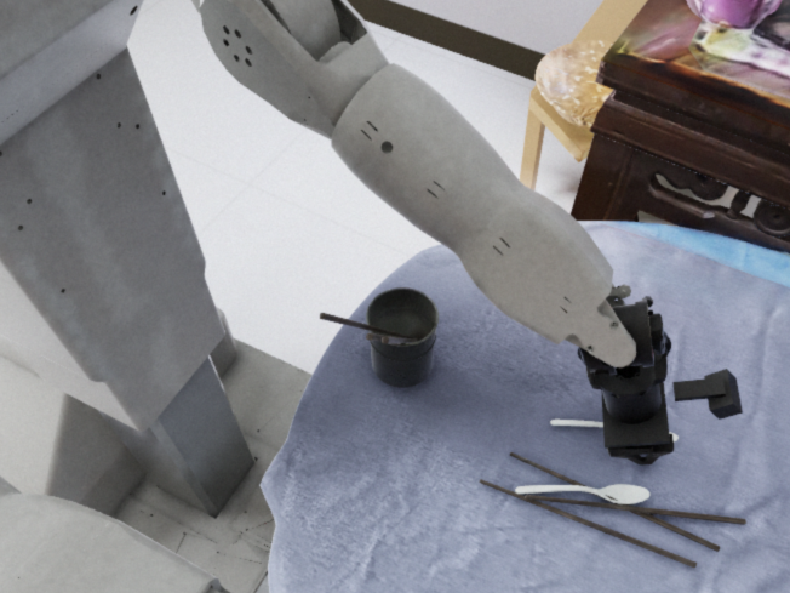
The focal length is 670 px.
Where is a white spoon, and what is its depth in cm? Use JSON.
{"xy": [633, 494], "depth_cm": 76.1}
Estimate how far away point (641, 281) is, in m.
0.93
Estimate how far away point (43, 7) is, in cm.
39.4
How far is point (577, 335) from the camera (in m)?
0.59
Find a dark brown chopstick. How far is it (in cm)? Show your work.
Position in the image: (494, 486)
Edge pixels: (480, 480), (696, 565)
Apparent span = √((696 - 480)² + (565 - 480)²) = 232 px
True span ≈ 24.8 cm
Depth = focal length × true span / apparent span = 670 × 24.8 / 232 = 71.6 cm
